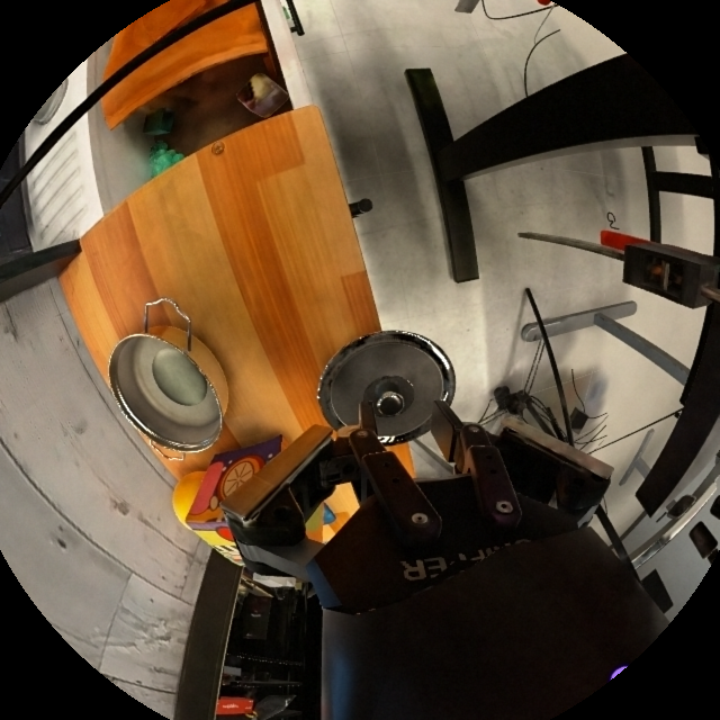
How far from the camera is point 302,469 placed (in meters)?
0.091

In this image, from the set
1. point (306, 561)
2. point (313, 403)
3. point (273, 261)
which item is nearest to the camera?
point (306, 561)

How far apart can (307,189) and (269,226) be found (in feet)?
0.098

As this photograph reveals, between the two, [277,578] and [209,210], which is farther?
[277,578]

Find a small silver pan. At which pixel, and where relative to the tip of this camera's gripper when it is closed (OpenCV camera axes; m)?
[156,362], offset (-0.180, -0.030, 0.008)

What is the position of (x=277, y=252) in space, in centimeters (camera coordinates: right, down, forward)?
(-4.7, -6.2, 14.8)

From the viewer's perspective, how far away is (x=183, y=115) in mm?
157

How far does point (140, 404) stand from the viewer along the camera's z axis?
17.7cm

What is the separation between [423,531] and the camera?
5.9 cm

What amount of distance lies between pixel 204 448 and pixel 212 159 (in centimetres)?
19.2

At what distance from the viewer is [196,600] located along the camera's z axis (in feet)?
0.608

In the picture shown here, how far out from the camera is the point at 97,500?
13.7 cm

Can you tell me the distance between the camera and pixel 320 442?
0.104 metres

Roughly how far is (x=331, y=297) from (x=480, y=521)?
137mm

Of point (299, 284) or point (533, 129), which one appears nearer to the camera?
point (299, 284)

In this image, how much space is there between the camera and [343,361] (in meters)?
0.181

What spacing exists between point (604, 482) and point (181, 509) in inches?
11.03

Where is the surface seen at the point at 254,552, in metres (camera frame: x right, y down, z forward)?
(-0.032, 0.058, 0.066)
